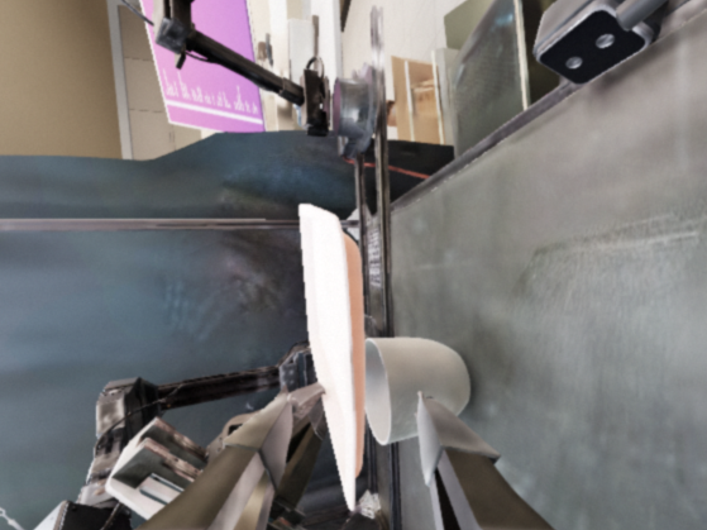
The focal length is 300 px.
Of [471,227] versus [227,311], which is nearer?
[471,227]

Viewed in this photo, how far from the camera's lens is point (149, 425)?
0.628 feet

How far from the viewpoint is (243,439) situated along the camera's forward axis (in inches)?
3.28

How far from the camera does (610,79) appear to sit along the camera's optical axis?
0.198 m

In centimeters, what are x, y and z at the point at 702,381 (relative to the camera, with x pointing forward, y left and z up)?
(14.0, -18.2, -6.2)

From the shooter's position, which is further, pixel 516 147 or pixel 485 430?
pixel 485 430

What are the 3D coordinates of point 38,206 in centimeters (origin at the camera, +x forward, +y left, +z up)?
(66.9, 65.4, 10.9)

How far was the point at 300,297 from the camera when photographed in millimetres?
819

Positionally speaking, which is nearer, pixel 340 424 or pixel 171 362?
pixel 340 424

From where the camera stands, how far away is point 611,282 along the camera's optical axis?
0.188 metres

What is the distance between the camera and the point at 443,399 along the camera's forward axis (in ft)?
0.987

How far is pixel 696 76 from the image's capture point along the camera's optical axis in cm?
15.7

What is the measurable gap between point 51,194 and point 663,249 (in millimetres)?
962

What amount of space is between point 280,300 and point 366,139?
1.459ft

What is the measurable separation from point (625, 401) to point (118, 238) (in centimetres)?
88.0

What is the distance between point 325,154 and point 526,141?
64.7 cm

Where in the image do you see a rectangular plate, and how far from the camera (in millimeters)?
[347,337], 107 millimeters

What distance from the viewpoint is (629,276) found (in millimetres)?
178
